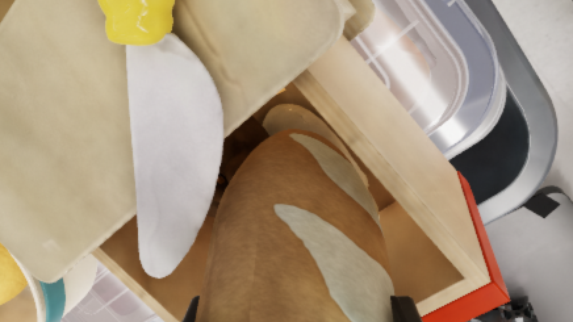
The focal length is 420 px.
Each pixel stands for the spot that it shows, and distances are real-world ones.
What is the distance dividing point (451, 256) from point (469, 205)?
5.3cm

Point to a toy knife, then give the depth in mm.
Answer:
[143,4], 97 mm

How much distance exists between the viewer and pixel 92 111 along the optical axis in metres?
0.127

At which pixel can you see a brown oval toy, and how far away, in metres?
(297, 275), 0.103 metres

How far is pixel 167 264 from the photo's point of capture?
13.7 cm

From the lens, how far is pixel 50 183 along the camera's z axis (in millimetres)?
142

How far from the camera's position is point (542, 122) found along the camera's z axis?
0.859ft

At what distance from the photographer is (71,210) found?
0.471 feet

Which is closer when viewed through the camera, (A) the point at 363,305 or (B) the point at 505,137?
(A) the point at 363,305

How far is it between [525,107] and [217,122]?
228 mm

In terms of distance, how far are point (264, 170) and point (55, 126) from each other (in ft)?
0.218

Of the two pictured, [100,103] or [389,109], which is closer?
[100,103]

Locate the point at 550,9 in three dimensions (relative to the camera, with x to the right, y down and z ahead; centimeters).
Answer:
(66.5, -38.0, 103.9)

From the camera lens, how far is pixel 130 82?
11.2cm

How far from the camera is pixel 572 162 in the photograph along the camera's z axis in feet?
3.748

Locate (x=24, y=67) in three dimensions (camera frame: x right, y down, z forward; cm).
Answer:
(-7.8, -2.8, 12.8)

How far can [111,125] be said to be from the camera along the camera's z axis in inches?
5.00

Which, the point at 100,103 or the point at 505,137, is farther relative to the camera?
the point at 505,137

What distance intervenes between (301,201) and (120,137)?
0.190ft
